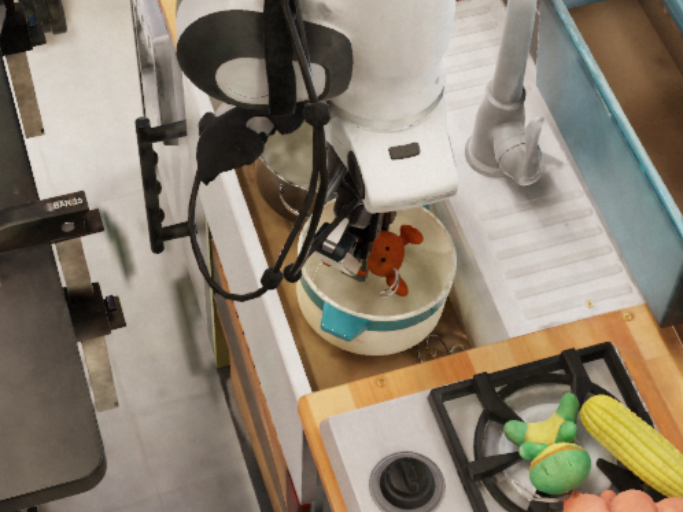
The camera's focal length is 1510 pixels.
How far does the stove knob at (399, 485) sit from the teal planter box at (672, 72)?
1: 72.5 centimetres
2: 35.4 centimetres
3: 8.5 centimetres
4: 17.3 centimetres

2

Checking: how far is the surface at (676, 430) from my camera right now?
1: 386.5 centimetres
2: 55.7 centimetres
3: 202.7 centimetres
4: 106.3 centimetres

4

If I'm looking through this camera, how far away is the surface at (612, 356)?
1: 106.5 centimetres
2: 26.2 centimetres
3: 66.7 centimetres
4: 41.8 centimetres

1

What distance is the surface at (329, 128) from the camera at?
1: 102.7 centimetres
2: 211.1 centimetres

1

Is the separation between the teal planter box at (672, 72) and the camera under 260 centimetres?
1: Yes
2: No

1

